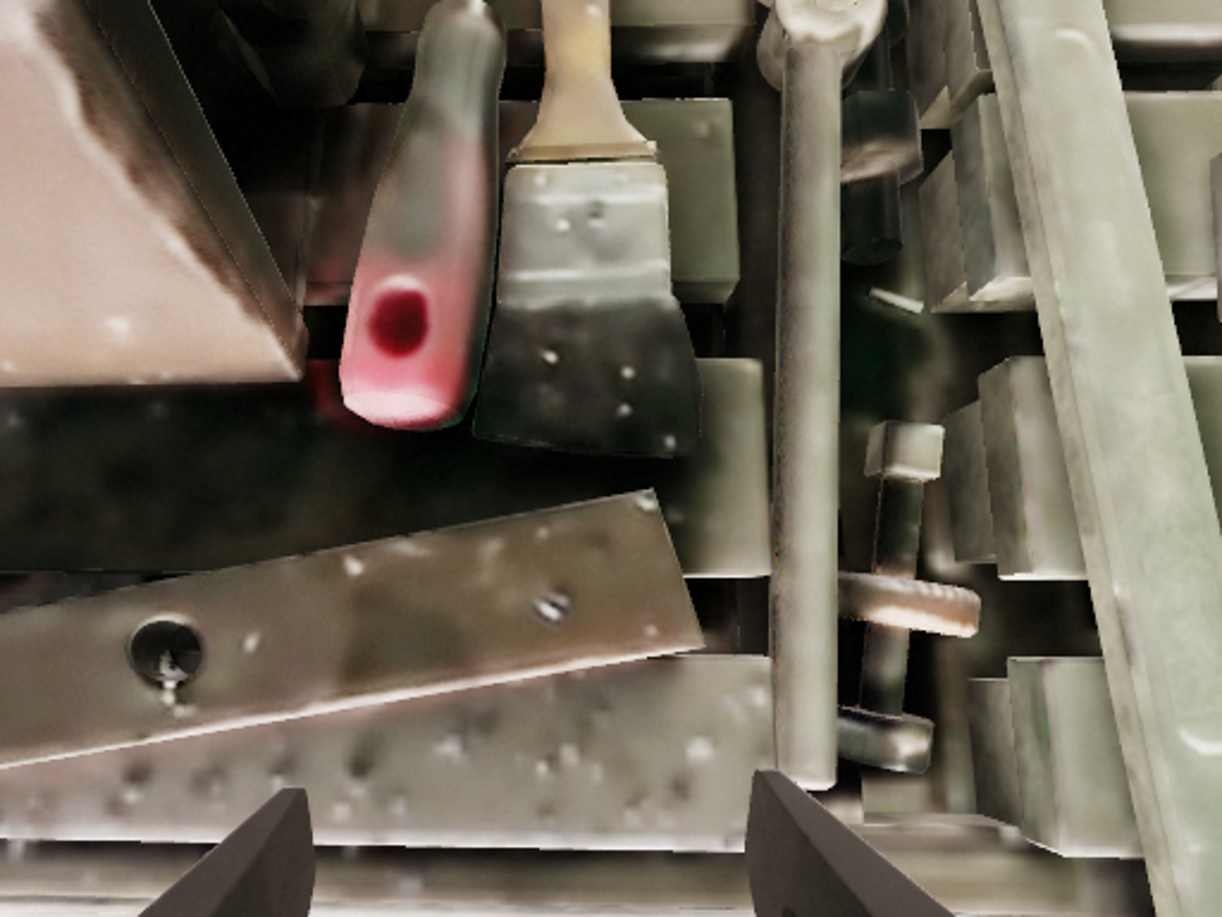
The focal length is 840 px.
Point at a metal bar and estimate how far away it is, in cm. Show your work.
Location: (583, 571)
Edges: (185, 575), (212, 730)
Span in the image = sqrt((212 - 185)^2 + (730 - 575)^2) = 157 px
Physical span ≈ 2.8 cm
Distance = focal length * physical span / span in the image = 840 * 2.8 / 157 = 15.0 cm
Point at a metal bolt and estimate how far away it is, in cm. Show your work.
Location: (908, 734)
Edges: (906, 771), (911, 423)
Span in the image = sqrt((911 - 906)^2 + (771 - 423)^2) = 348 px
Physical span ≈ 7.2 cm
Distance = focal length * physical span / span in the image = 840 * 7.2 / 348 = 17.4 cm
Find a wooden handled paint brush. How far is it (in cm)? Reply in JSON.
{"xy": [585, 251], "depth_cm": 17.2}
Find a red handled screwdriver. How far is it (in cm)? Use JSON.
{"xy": [423, 247], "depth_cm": 16.1}
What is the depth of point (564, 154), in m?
0.181
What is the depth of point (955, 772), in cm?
19.1
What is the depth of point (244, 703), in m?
0.149
